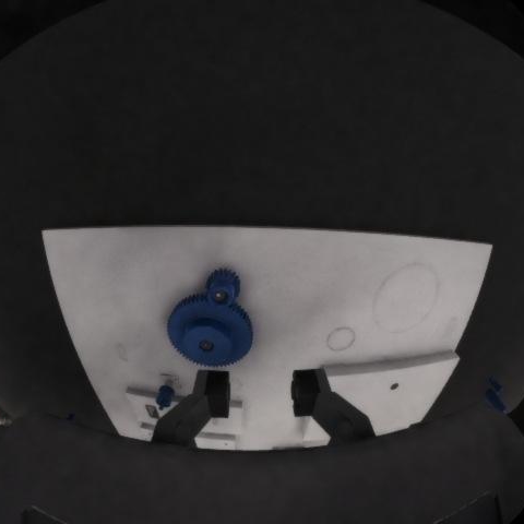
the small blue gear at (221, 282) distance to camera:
6 in
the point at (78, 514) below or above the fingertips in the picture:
below
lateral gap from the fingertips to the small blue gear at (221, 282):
left: 1 in
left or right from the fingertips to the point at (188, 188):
left
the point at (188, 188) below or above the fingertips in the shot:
above
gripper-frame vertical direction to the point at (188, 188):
up
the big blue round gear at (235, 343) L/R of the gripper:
left
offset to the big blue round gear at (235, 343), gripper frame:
left: 1 in, then down: 1 in, then forward: 2 in
